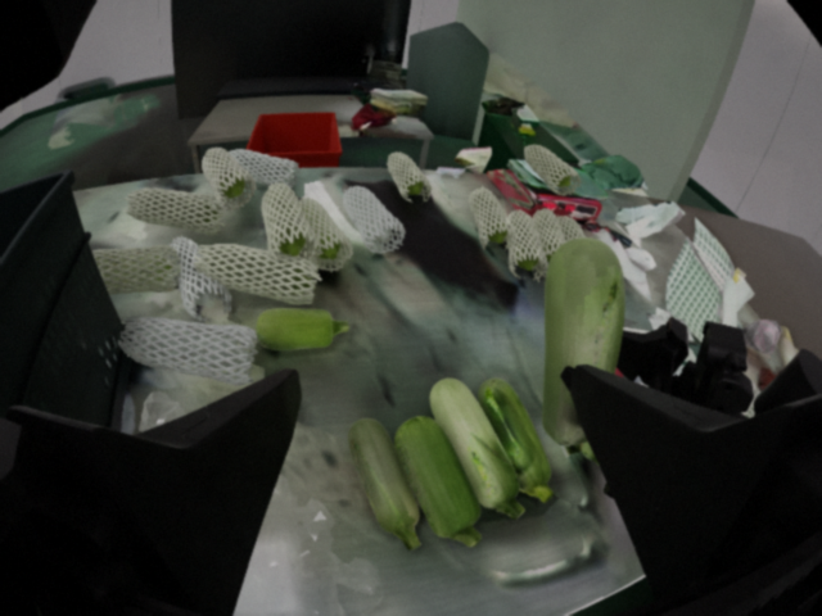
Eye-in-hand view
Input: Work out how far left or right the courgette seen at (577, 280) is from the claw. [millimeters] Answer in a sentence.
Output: Lining my fingers up with the courgette seen at (577, 280) takes a sideways move of 103 mm to the right.
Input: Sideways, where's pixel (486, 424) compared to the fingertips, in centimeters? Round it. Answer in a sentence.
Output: I need to move sideways to line up with pixel (486, 424), and the move is 10 cm to the right.
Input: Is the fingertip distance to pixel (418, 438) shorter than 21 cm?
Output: No
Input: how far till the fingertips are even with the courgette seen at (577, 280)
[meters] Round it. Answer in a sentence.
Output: Projected onto the approach axis, the distance from the fingertips to the courgette seen at (577, 280) comes to 0.13 m.
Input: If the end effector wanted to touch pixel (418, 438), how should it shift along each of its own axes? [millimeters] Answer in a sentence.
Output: Go 1 mm to the right, 250 mm down and 299 mm forward.
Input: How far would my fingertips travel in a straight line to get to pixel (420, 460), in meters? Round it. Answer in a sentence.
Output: The gap from the gripper tips to pixel (420, 460) is around 0.38 m.
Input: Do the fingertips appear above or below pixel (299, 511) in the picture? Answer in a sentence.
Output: The fingertips appear above pixel (299, 511) in the picture.
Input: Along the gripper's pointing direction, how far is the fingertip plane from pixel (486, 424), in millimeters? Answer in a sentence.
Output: Pixel (486, 424) lies ahead of the gripper tips, along the gripper axis, by 334 mm.
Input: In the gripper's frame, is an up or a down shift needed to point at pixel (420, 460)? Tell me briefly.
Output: Move down.
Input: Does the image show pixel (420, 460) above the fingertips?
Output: No.
